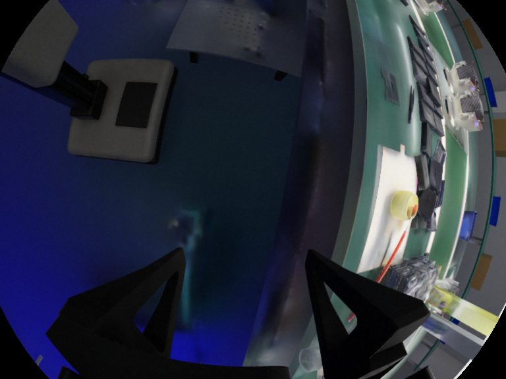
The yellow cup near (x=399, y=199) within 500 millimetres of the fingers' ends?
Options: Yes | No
Yes
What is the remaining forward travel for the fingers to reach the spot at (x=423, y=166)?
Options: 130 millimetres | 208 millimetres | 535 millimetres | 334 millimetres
208 millimetres
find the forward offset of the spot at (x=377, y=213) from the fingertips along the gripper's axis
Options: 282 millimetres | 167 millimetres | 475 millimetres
167 millimetres
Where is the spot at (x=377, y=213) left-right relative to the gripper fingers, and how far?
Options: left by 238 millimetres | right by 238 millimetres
right by 238 millimetres
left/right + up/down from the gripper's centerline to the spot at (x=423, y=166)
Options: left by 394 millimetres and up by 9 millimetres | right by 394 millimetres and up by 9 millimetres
right by 394 millimetres and up by 9 millimetres
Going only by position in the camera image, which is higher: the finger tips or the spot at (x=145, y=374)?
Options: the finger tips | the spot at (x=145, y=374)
the finger tips
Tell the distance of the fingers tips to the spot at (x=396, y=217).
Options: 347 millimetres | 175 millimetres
347 millimetres
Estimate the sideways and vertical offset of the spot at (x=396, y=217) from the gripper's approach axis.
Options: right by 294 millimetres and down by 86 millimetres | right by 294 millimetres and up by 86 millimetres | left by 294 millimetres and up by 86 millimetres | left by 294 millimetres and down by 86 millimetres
right by 294 millimetres and down by 86 millimetres
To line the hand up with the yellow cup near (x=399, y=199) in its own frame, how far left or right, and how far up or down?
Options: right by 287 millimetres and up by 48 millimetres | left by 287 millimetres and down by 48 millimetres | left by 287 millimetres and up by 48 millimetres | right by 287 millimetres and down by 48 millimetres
right by 287 millimetres and down by 48 millimetres
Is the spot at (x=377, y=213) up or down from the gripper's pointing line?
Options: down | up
down
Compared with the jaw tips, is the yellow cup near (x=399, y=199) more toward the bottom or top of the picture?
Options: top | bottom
top
